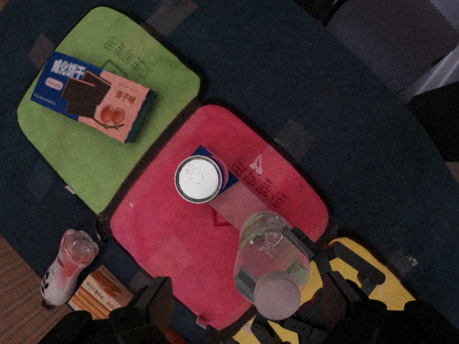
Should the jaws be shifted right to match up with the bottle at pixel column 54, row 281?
no

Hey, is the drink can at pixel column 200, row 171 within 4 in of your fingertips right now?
no

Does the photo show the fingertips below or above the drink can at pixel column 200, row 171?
below

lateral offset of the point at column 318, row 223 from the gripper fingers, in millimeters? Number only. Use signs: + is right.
118

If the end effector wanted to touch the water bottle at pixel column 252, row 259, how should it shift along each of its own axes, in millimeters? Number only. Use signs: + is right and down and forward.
[4, 12, 84]

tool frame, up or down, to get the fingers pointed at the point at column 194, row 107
up

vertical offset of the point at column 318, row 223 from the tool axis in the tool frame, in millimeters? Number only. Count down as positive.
35

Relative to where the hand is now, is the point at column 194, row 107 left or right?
left

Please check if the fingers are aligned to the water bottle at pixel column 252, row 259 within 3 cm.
yes

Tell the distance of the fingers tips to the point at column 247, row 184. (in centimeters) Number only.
31.5

